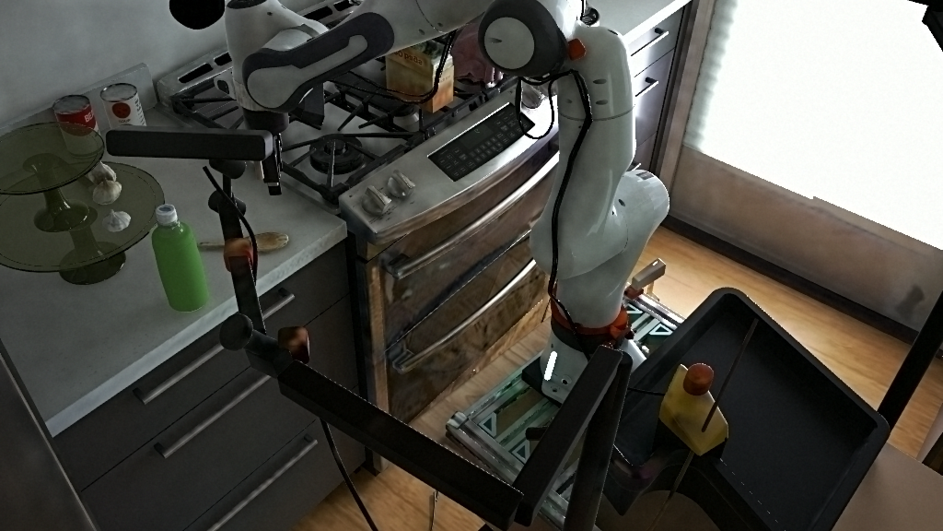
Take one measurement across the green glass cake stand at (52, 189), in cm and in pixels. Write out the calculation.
Actual size ~ 19.2 cm
Opposite edges: (52, 121), (52, 232)
Size in pixels = 232 - 121 = 111 px
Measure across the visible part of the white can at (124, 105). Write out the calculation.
Actual size ~ 7.2 cm
Opposite edges: (105, 111), (139, 102)
Size in pixels = sqrt((139 - 105)**2 + (111 - 102)**2) = 35 px
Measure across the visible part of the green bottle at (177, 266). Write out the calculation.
Actual size ~ 7.0 cm
Opposite edges: (158, 271), (201, 260)
Size in pixels = sqrt((201 - 158)**2 + (271 - 260)**2) = 44 px
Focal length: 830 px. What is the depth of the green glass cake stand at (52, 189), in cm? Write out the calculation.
Depth = focal length * actual size / size in pixels = 830 * 19.2 / 111 = 143.6 cm
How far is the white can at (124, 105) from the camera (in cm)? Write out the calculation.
Depth = focal length * actual size / size in pixels = 830 * 7.2 / 35 = 170.7 cm
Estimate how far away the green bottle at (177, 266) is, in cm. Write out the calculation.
Depth = focal length * actual size / size in pixels = 830 * 7.0 / 44 = 132.0 cm
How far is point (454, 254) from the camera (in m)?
1.963
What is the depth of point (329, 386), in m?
0.816
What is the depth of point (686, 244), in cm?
299.1
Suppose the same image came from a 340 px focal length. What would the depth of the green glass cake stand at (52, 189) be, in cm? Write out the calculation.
Depth = focal length * actual size / size in pixels = 340 * 19.2 / 111 = 58.8 cm
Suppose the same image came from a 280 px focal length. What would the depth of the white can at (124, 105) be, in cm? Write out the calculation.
Depth = focal length * actual size / size in pixels = 280 * 7.2 / 35 = 57.6 cm
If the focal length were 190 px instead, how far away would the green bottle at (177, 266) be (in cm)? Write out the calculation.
Depth = focal length * actual size / size in pixels = 190 * 7.0 / 44 = 30.2 cm
